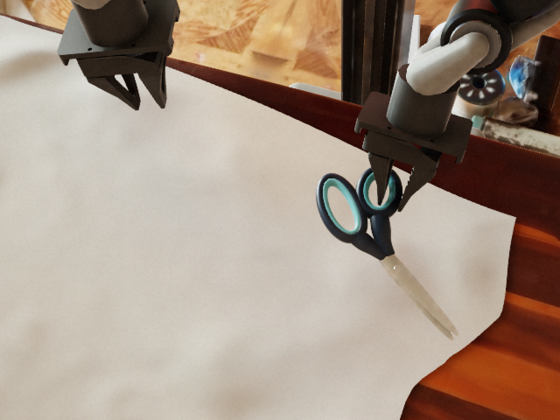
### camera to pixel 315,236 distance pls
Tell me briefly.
Estimated at 35.9in.

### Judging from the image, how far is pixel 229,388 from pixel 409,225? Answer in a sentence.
The distance is about 11.1in.

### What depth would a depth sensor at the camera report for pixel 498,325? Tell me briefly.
Approximately 33.5in.

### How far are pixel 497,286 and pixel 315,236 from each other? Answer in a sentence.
I get 8.4in.

